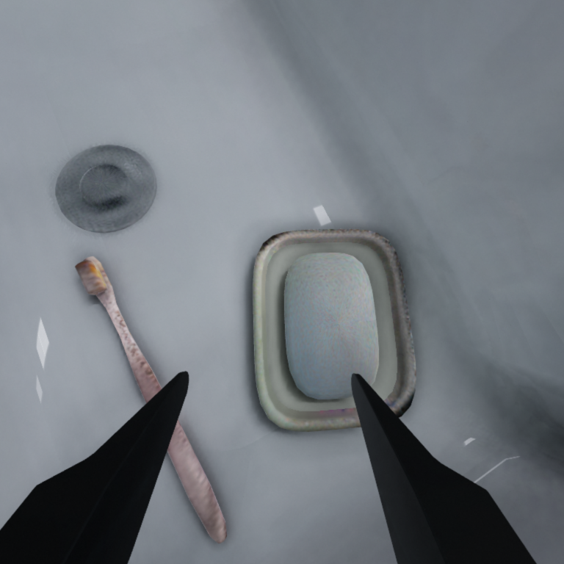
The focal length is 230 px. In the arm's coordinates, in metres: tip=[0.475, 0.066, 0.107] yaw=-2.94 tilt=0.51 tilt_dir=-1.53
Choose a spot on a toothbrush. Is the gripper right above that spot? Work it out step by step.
Toothbrush: at (194, 472)
Where the gripper would land: (264, 338)
Error right in the picture ≈ -0.041 m
Error up in the picture ≈ -0.074 m
Picture right, in the arm's axes = (cos(yaw), sin(yaw)) = (cos(-2.94), sin(-2.94)) = (-0.980, -0.200)
Picture up, in the arm's axes = (-sin(yaw), cos(yaw)) = (0.200, -0.980)
Move = error right × picture right + error up × picture up = -0.041 × (-0.980, -0.200) + (-0.074) × (0.200, -0.980) = (0.025, 0.081) m
New position = tip + move = (0.475, 0.066) + (0.025, 0.081) = (0.500, 0.147) m
Distance to move = √(0.025² + 0.081²) = 0.085 m
Lined up (within 0.02 m)? 0.085 ≥ 0.02, so no
